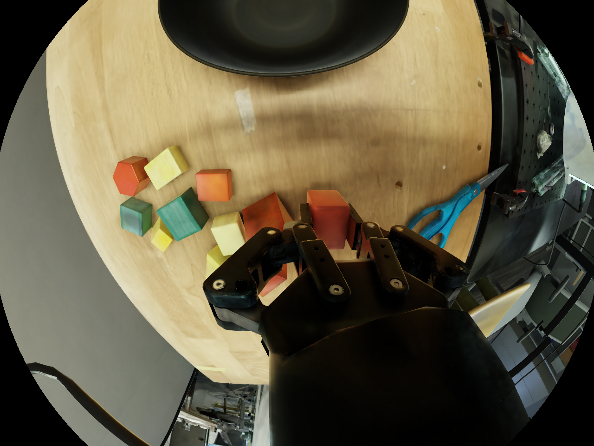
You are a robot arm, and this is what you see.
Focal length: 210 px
Prompt: Report the depth value at the spot at pixel (145, 174).
Response: 17.4 centimeters.

Prompt: I want to know how far the yellow rectangular block seen at (162, 176) is from the camera.
Response: 17.1 centimeters.

Prompt: What's the camera depth reading for the small red block seen at (210, 190)?
Response: 18.4 centimeters.

Prompt: ok so the spot at pixel (458, 238) and the blue scissors seen at (464, 196), which one is further away from the camera in this shot
Response: The spot at pixel (458, 238).

